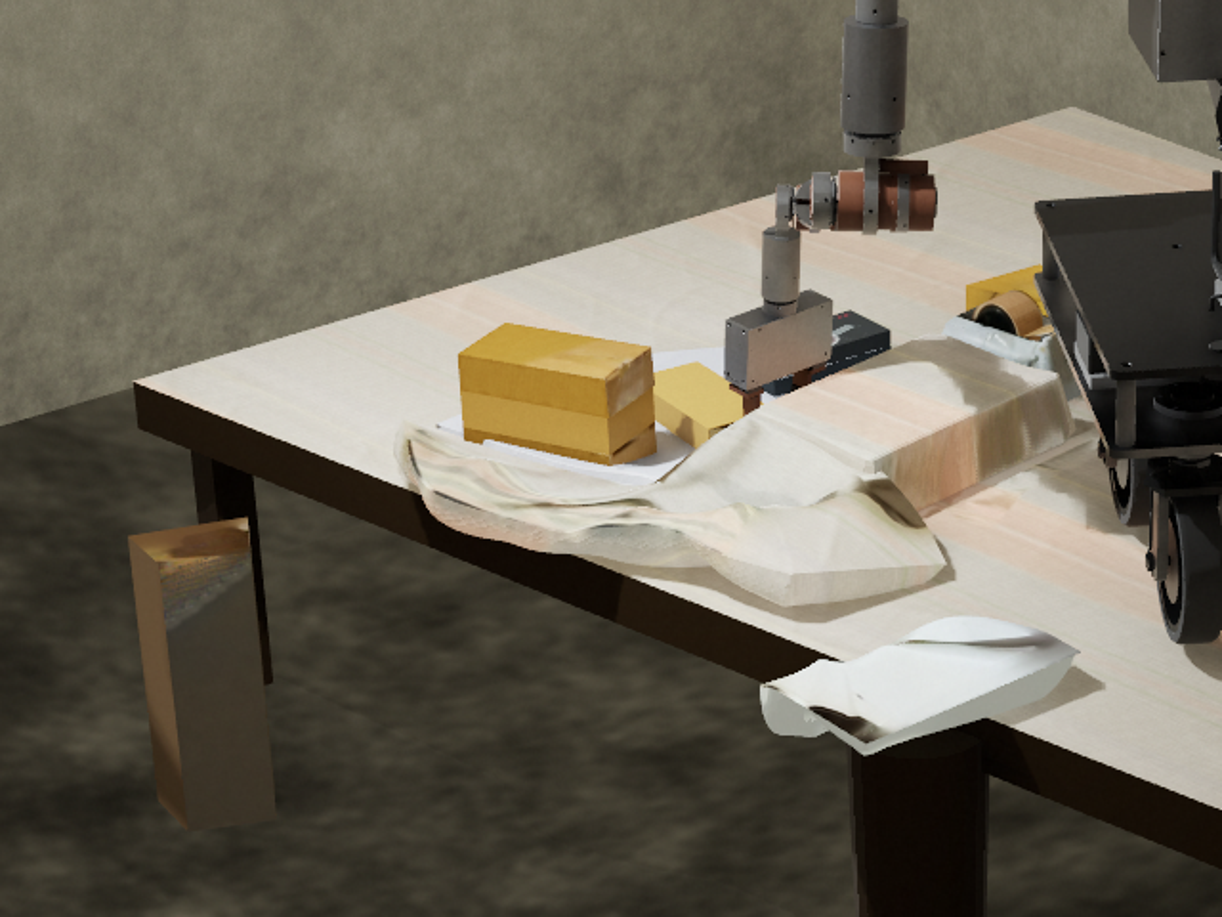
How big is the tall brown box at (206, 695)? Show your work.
Actual size ≈ 40.0 cm
Opposite edges: (187, 527), (221, 827)
Apparent size = sqrt((221 - 187)^2 + (827 - 527)^2) = 302 px
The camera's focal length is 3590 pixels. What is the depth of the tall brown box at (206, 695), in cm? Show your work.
Distance from the camera = focal length * actual size / apparent size = 3590 * 40.0 / 302 = 475.5 cm
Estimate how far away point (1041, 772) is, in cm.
385.8
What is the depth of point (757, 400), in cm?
450.1
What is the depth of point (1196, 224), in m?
4.129
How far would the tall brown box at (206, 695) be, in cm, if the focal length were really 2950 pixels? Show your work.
Distance from the camera = focal length * actual size / apparent size = 2950 * 40.0 / 302 = 390.7 cm
